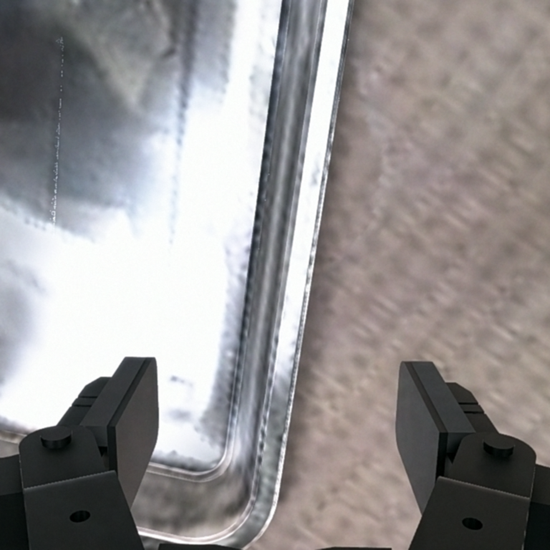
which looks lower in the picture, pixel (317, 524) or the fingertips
In the picture, pixel (317, 524) appears lower than the fingertips.
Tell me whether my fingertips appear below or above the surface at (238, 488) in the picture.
In the picture, the fingertips are above the surface at (238, 488).
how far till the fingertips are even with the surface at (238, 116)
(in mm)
That'd be 62 millimetres.
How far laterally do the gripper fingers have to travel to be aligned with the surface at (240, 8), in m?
From here, 0.011 metres to the left.
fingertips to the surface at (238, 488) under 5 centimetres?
nope
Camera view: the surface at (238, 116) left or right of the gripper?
Looks like left.
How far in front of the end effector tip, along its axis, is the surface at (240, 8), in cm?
Roughly 6.2 centimetres ahead of the tips.
